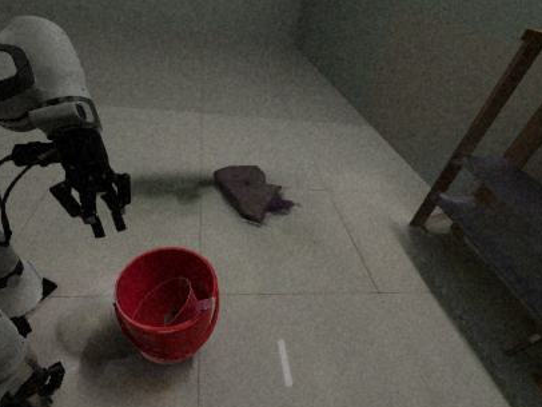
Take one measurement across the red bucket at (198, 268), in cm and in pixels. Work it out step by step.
Real span ≈ 24.5 cm
Edge pixels: (129, 340), (208, 262)
Apparent span = √((208 − 129)² + (340 − 262)²) = 111 px
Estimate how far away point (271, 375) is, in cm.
79.4
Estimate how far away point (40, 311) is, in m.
0.846
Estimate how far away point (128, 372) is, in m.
0.757
